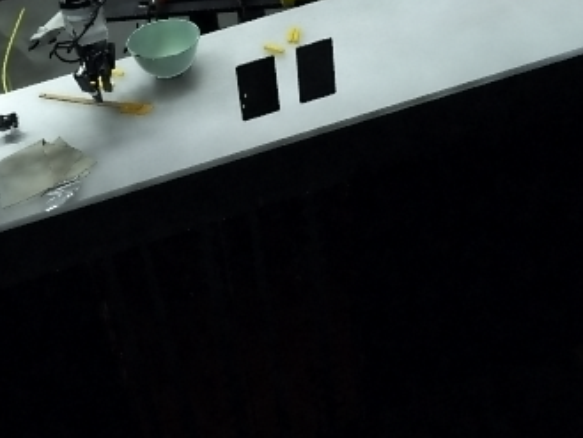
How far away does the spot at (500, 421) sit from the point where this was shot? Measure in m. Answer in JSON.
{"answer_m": 2.67}
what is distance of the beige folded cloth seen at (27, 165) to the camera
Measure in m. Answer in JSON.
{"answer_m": 2.15}
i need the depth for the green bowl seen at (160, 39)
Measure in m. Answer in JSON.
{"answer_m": 2.42}
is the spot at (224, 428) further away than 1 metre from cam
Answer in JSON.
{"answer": true}
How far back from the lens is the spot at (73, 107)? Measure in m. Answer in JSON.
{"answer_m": 2.33}
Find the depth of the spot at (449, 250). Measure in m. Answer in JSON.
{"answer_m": 2.33}
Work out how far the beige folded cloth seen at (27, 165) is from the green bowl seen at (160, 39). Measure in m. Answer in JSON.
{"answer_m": 0.47}
